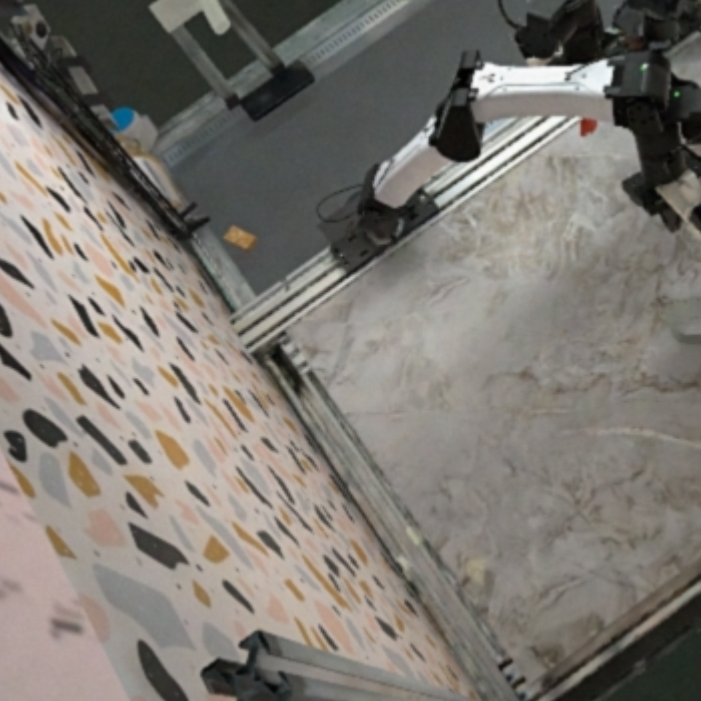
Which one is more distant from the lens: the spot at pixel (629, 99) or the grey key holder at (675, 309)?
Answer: the grey key holder at (675, 309)
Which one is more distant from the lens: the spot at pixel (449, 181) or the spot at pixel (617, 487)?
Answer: the spot at pixel (449, 181)
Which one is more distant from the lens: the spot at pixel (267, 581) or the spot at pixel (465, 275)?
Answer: the spot at pixel (465, 275)
